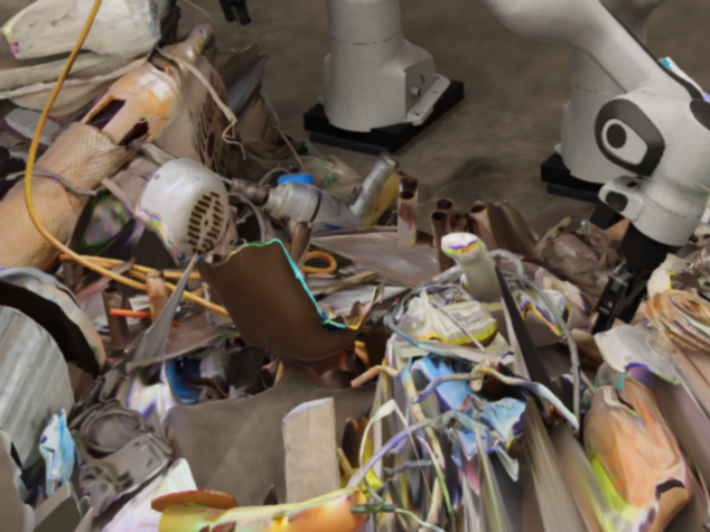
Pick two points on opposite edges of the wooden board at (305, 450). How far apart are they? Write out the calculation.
Actual span ≈ 6.4 cm
Edges: (284, 451), (337, 449)
Span in pixels = √((337 - 284)² + (451 - 449)²) = 53 px
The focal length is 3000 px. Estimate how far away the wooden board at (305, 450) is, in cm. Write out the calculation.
Distance from the camera = focal length × actual span / span in pixels = 3000 × 6.4 / 53 = 362.3 cm
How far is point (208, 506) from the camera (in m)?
3.59
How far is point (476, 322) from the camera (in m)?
3.77
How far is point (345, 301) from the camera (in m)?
3.97
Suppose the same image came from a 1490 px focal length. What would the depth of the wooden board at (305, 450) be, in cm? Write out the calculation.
Distance from the camera = focal length × actual span / span in pixels = 1490 × 6.4 / 53 = 179.9 cm
